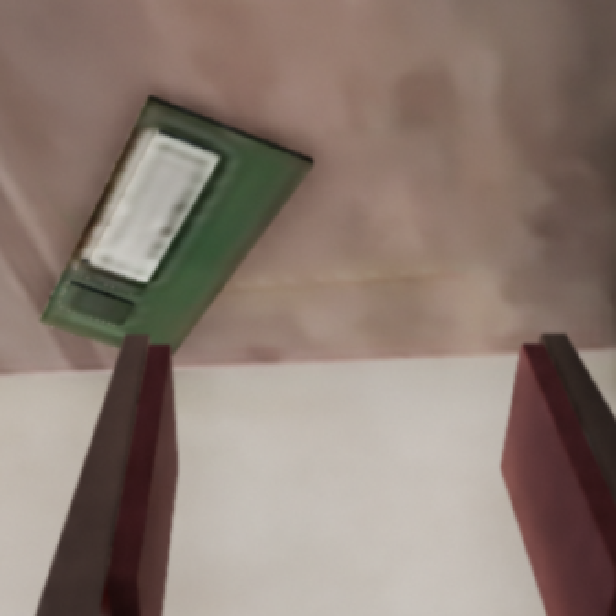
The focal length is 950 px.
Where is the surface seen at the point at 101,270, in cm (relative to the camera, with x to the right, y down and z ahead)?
(-4.0, -0.7, 18.4)

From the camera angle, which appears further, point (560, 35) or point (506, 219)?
point (506, 219)

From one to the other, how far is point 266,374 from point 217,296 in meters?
0.026

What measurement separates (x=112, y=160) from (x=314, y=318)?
0.055 metres

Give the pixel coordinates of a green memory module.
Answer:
[140,277]

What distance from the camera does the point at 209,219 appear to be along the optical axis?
0.172m

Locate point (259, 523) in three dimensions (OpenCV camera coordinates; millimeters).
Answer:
(-10, 42, 187)

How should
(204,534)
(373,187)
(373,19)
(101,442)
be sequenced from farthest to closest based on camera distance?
(204,534) → (373,187) → (373,19) → (101,442)

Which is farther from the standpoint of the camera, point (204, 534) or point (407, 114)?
point (204, 534)

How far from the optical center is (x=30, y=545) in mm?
193

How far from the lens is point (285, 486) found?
191 millimetres

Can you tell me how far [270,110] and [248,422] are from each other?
75mm

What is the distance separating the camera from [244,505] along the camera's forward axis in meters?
0.190

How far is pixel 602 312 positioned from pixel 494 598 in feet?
0.191

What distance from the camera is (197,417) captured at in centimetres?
20.5

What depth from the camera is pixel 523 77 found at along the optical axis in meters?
0.144

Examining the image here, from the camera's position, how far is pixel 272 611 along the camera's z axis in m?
0.175

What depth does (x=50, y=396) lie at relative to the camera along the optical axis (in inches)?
8.54
